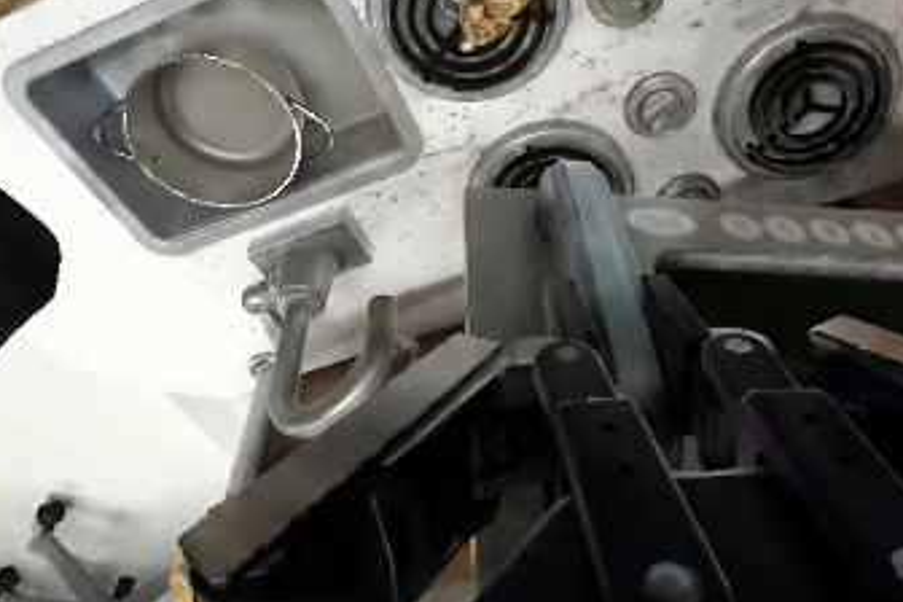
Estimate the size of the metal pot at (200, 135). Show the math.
Actual span ≈ 13.5 cm
Opposite edges: (152, 177), (290, 70)
Apparent span = √((290 − 152)² + (177 − 70)²) = 175 px
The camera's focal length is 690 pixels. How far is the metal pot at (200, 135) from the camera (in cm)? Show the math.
Distance = focal length × actual span / apparent span = 690 × 13.5 / 175 = 53.2 cm
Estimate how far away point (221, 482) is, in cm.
174.0
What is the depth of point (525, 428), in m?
0.118
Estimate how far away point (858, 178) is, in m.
0.560
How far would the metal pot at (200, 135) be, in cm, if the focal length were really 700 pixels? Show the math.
Distance = focal length × actual span / apparent span = 700 × 13.5 / 175 = 54.0 cm
